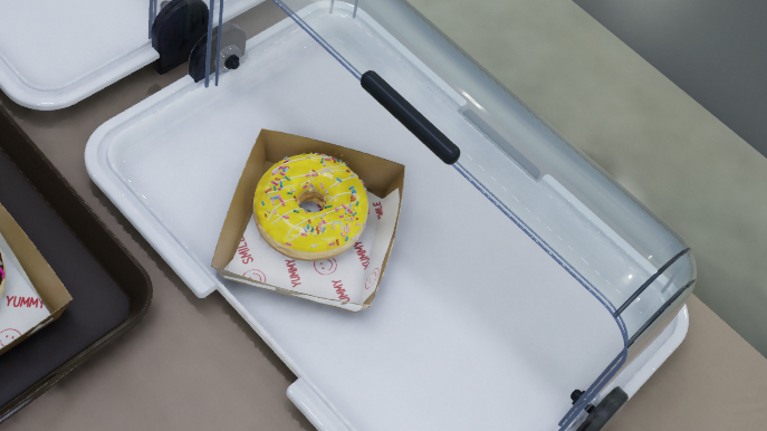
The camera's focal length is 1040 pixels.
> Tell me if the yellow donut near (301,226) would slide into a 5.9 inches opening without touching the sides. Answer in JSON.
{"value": true}
